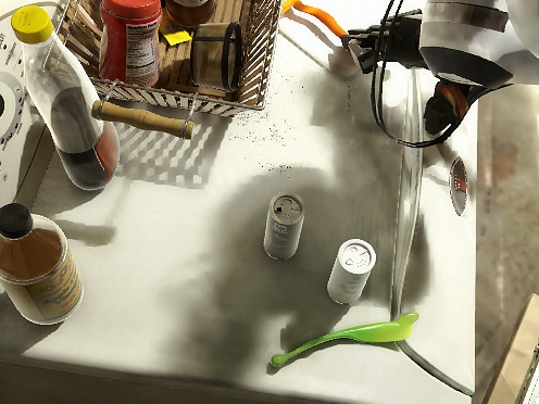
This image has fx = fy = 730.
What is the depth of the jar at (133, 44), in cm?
86.8
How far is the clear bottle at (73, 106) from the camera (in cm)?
79.2
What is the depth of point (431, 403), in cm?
85.4
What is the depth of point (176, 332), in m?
0.801
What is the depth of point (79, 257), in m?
0.826
